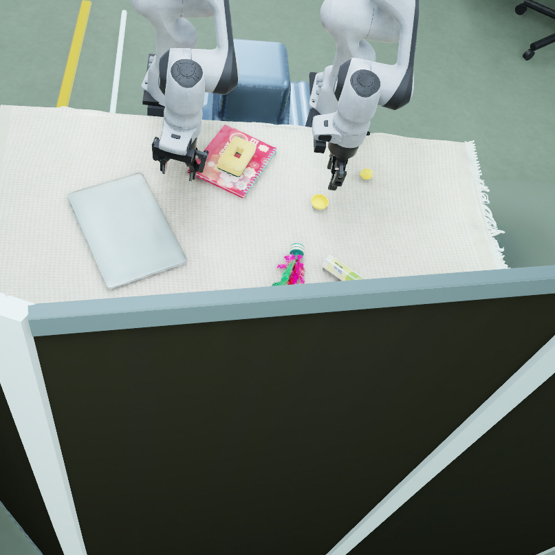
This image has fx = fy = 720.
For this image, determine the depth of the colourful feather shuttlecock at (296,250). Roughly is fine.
184cm

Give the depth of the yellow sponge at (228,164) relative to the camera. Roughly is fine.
194cm

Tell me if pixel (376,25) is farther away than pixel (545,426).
Yes

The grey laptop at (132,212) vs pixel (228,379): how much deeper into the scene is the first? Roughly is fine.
111cm

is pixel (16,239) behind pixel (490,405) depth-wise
Yes

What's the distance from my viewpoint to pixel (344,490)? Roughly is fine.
120cm

